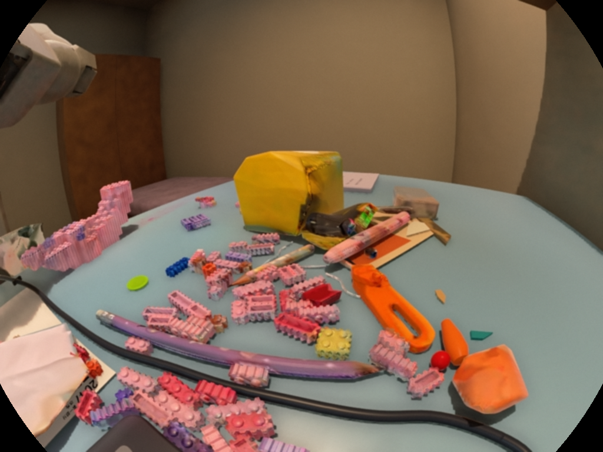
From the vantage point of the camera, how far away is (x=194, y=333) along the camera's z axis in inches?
3.94

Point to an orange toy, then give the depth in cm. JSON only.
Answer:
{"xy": [475, 381], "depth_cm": 5.8}

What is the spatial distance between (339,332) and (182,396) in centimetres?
7.8

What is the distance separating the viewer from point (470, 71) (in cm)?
80.7

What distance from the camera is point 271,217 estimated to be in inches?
8.49

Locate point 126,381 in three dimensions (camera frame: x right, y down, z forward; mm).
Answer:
(-79, 70, 69)

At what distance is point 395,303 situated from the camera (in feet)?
0.404

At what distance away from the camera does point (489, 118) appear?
67.2cm

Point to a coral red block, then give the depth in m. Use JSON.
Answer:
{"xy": [252, 420], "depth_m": 0.059}

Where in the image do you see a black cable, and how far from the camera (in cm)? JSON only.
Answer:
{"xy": [144, 359], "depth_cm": 8.3}

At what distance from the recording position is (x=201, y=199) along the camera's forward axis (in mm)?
324

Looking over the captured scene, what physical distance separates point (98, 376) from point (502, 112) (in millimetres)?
1051

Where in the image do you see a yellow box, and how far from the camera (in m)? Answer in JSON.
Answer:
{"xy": [270, 206], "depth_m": 0.211}

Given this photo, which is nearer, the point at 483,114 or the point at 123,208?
the point at 123,208

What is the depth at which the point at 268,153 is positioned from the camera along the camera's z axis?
0.658 feet

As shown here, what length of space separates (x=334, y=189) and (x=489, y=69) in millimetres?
993

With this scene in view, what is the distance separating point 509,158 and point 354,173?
0.566 m

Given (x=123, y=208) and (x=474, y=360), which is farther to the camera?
(x=123, y=208)

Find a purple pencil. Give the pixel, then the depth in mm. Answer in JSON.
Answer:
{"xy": [357, 372], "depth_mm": 83}

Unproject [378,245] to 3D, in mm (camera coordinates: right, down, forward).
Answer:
(68, 17, 199)

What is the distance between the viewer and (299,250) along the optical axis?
0.184 meters

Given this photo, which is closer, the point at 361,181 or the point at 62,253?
the point at 62,253
